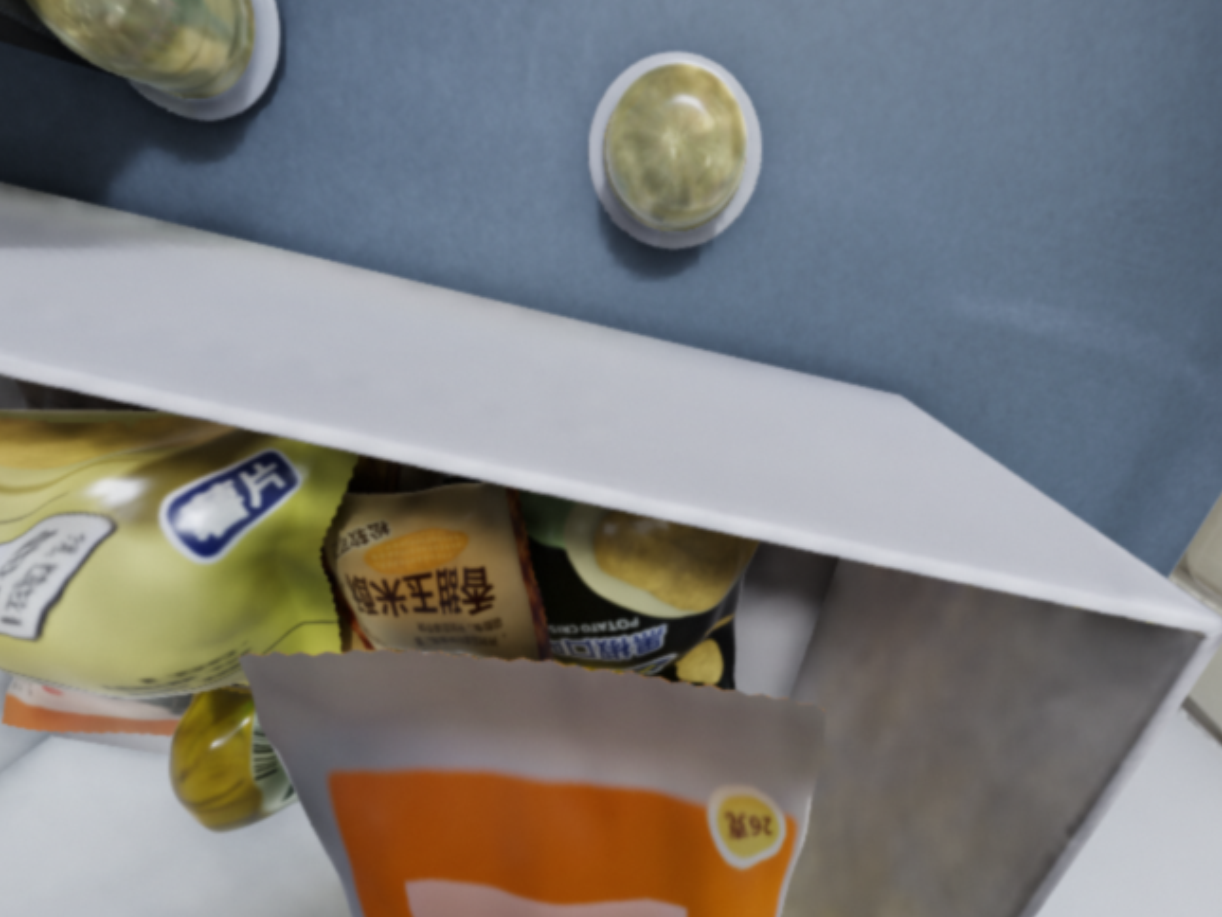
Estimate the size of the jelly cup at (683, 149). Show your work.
Actual span ≈ 4.8 cm
Opposite edges: (587, 149), (761, 149)
Span in the image = 761 − 587 = 174 px
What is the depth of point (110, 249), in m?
0.130
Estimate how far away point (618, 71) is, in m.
0.163
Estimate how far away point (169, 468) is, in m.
0.138
